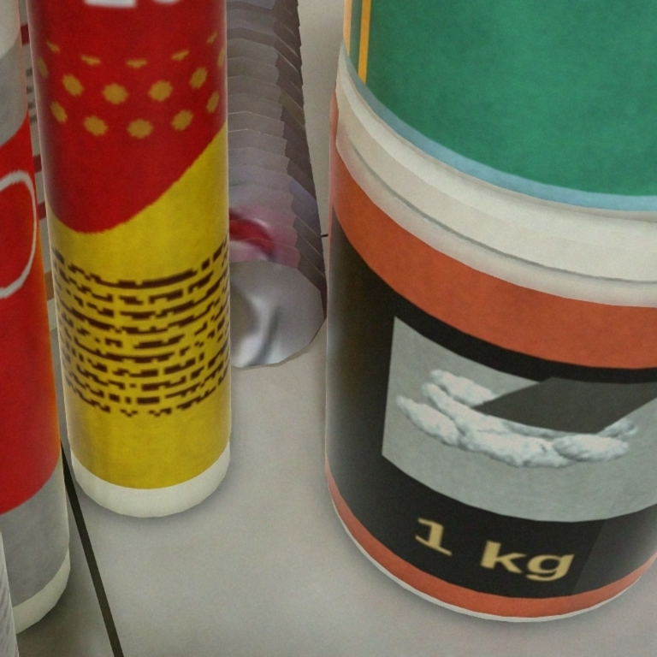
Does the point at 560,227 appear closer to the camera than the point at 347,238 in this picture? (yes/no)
Yes.
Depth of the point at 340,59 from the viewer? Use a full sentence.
In this image, the depth of the point at 340,59 is roughly 27.1 centimetres.
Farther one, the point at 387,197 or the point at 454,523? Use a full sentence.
Comparing the point at 454,523 and the point at 387,197, the more distant object is the point at 454,523.
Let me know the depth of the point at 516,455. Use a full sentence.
The point at 516,455 has a depth from the camera of 27.9 centimetres.
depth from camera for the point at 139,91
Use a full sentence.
The point at 139,91 has a depth from the camera of 25.3 centimetres.
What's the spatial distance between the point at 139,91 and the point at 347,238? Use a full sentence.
The 3D distance between the point at 139,91 and the point at 347,238 comes to 5.5 centimetres.
